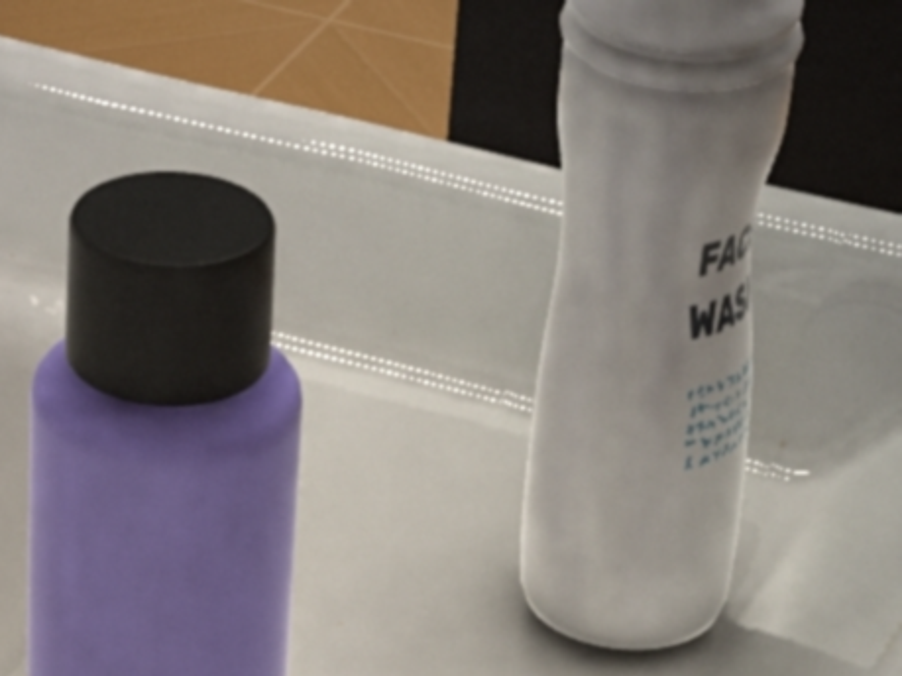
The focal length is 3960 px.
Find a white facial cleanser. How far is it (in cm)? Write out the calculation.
Pixel: (661, 232)
Edges: (548, 312), (752, 327)
Size in pixels = sqrt((752 - 548)^2 + (327 - 312)^2) = 205 px
Actual size ≈ 3.5 cm
Distance = focal length * actual size / size in pixels = 3960 * 3.5 / 205 = 67.6 cm
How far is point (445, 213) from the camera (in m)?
0.788
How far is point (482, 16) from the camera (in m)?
1.002
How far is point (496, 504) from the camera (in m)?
0.739
